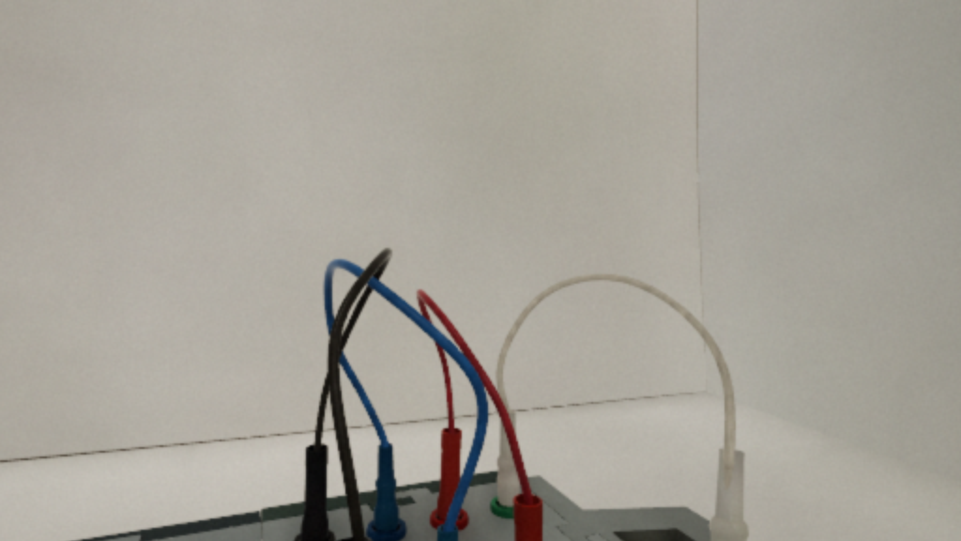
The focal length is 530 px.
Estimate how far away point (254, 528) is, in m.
0.180
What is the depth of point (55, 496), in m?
0.370
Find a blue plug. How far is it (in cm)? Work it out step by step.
Position in the image: (381, 508)
Edges: (386, 447), (386, 531)
Span in pixels = 531 - 447 = 84 px
Real span ≈ 2.6 cm
Distance from the camera = focal length × real span / span in pixels = 530 × 2.6 / 84 = 16.4 cm
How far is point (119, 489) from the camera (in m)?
0.381
